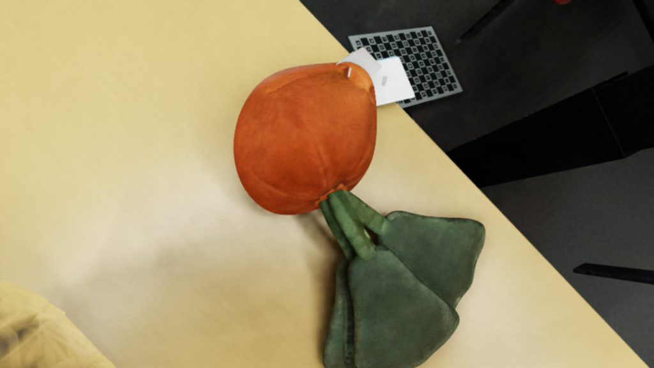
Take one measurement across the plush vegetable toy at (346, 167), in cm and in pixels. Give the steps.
Physical size ≈ 18.2 cm
Opposite edges: (300, 65), (431, 356)
Size in pixels = √((431 − 300)² + (356 − 65)²) = 319 px
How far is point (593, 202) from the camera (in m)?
1.128
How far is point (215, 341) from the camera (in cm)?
25.2
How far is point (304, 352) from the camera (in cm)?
25.8
